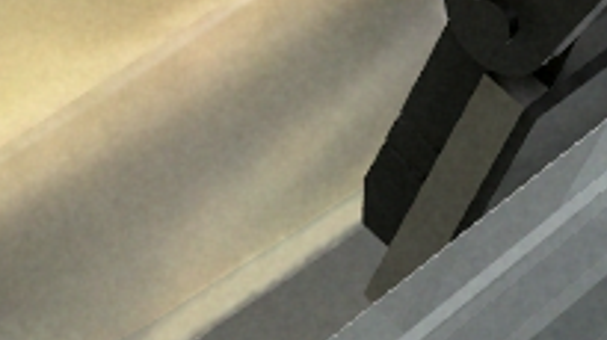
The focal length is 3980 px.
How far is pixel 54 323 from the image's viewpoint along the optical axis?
0.406m

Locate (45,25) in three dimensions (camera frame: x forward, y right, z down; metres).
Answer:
(0.413, -0.027, -0.015)

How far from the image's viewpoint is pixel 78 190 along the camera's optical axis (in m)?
0.404

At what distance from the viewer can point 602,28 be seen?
36.9cm

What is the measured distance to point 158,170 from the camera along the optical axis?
16.19 inches

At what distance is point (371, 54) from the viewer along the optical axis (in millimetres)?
431

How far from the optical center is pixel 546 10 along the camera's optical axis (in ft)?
1.175

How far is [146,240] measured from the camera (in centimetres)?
41.2

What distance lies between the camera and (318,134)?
428 mm

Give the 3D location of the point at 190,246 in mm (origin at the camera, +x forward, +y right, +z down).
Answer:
(417, -12, 8)

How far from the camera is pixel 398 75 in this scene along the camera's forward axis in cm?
43.6

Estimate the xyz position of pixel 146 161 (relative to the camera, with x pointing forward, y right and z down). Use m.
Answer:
(0.410, -0.016, -0.001)
